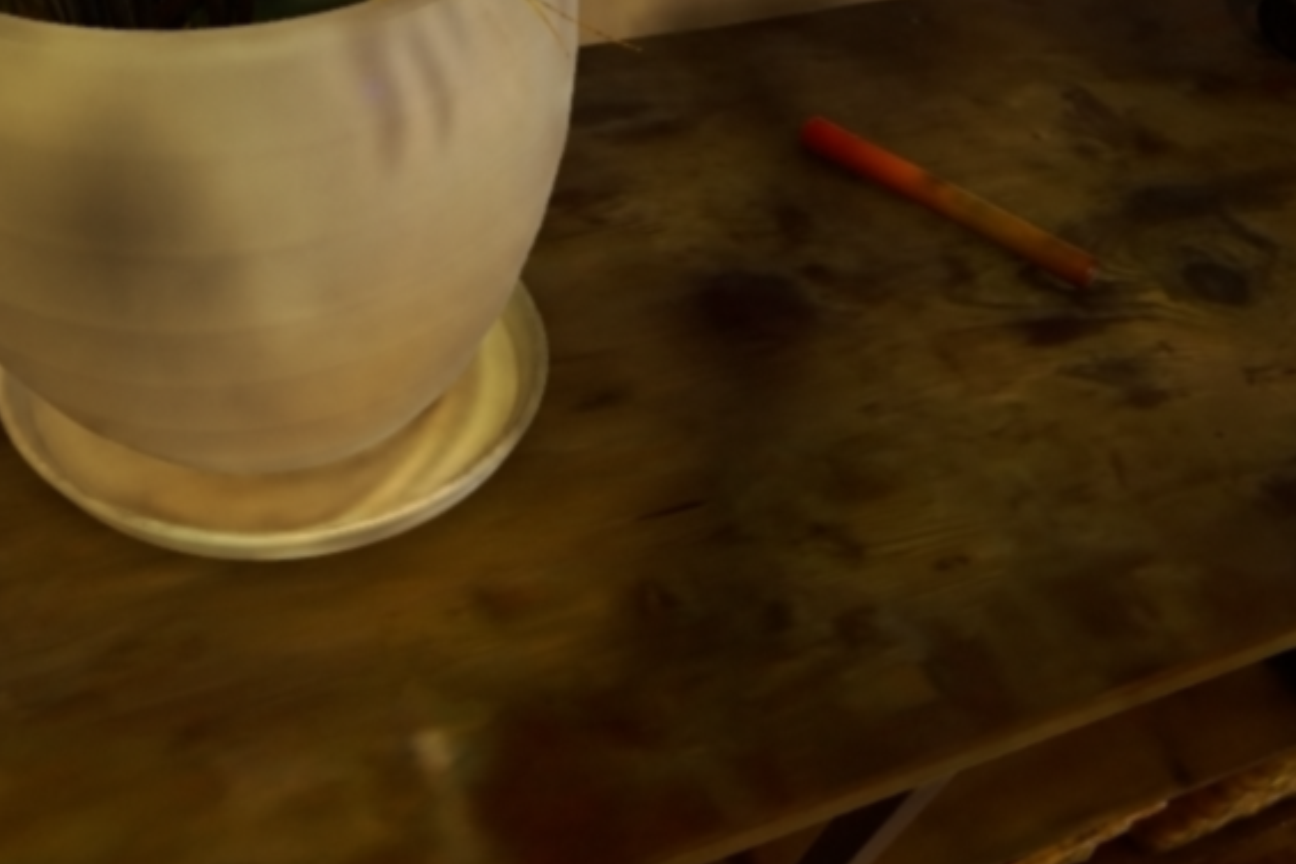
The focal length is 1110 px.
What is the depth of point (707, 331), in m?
0.39
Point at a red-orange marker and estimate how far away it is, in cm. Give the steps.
Position in the image: (985, 216)
Edge pixels: (803, 127), (1095, 277)
Apparent size = √((1095 − 803)² + (277 − 127)²) = 328 px
Actual size ≈ 12.7 cm
Depth = focal length × actual size ÷ apparent size = 1110 × 12.7 ÷ 328 = 43.0 cm
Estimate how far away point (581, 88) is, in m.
0.48
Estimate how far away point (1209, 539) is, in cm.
35.0
